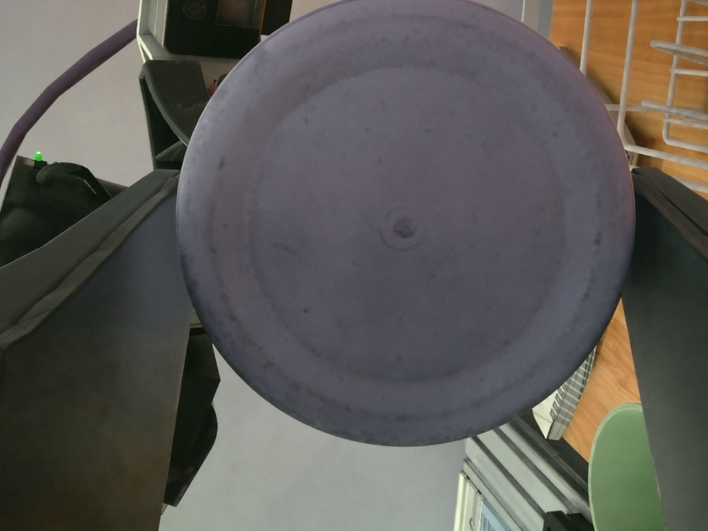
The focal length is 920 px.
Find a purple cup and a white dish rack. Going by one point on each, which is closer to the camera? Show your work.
Purple cup: pixel (497, 185), depth ≈ 12.1 cm
White dish rack: pixel (686, 112), depth ≈ 44.4 cm
Comparison: 12.1 < 44.4
Answer: purple cup
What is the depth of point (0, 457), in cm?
8.3
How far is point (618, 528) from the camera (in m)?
0.439
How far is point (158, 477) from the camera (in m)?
0.131
